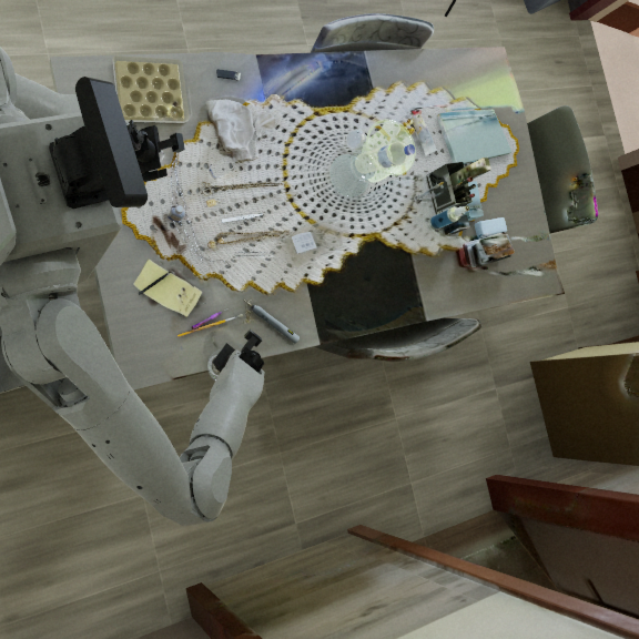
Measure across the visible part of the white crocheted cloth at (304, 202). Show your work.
Physical size ≈ 60.7 cm
Edge pixels: (294, 98), (312, 283)
Apparent size = √((312 − 294)² + (283 − 98)²) = 186 px
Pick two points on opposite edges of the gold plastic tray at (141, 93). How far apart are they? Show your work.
Physical size ≈ 19.7 cm
Edge pixels: (150, 57), (150, 121)
Apparent size = 121 − 57 = 64 px
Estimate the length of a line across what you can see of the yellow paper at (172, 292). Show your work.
Physical size ≈ 12.7 cm
Edge pixels: (157, 284), (196, 305)
Apparent size = √((196 − 157)² + (305 − 284)²) = 44 px
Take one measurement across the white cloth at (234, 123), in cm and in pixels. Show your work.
Physical size ≈ 17.4 cm
Edge pixels: (206, 103), (252, 136)
Apparent size = √((252 − 206)² + (136 − 103)²) = 57 px
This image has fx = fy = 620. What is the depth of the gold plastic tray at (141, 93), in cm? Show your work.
Depth = focal length × physical size ÷ apparent size = 620 × 19.7 ÷ 64 = 190.8 cm
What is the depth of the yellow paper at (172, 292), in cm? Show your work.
Depth = focal length × physical size ÷ apparent size = 620 × 12.7 ÷ 44 = 179.0 cm
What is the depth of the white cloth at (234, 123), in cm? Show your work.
Depth = focal length × physical size ÷ apparent size = 620 × 17.4 ÷ 57 = 189.3 cm
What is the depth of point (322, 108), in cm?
205.6
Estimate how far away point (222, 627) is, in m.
2.098
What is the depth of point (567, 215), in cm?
241.5
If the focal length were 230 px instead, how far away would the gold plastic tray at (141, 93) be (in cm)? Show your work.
Depth = focal length × physical size ÷ apparent size = 230 × 19.7 ÷ 64 = 70.8 cm
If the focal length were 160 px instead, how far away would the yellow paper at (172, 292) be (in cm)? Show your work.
Depth = focal length × physical size ÷ apparent size = 160 × 12.7 ÷ 44 = 46.2 cm
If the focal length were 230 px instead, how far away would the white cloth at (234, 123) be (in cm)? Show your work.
Depth = focal length × physical size ÷ apparent size = 230 × 17.4 ÷ 57 = 70.2 cm
